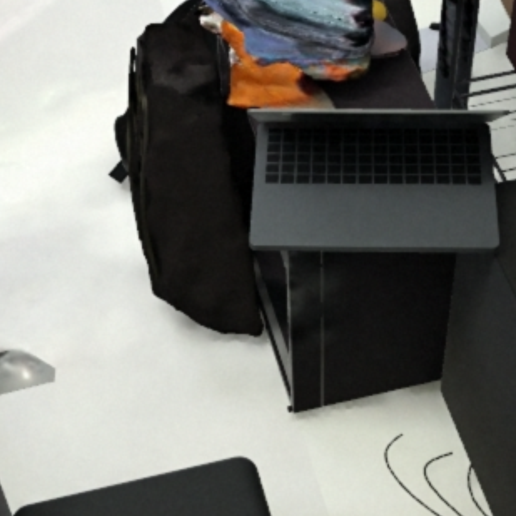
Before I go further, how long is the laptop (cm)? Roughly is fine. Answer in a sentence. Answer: From one end to the other, the laptop is roughly 30 centimeters.
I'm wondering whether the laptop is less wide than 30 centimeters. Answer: Yes
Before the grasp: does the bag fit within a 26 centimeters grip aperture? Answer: Yes
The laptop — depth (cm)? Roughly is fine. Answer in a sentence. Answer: The laptop appears at a camera distance of 164 centimeters.
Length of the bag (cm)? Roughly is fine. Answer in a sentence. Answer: The overall length of the bag works out to 47 centimeters.
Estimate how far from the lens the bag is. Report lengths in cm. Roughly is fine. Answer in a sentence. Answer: From the viewpoint of this photo, the bag is 193 centimeters away.
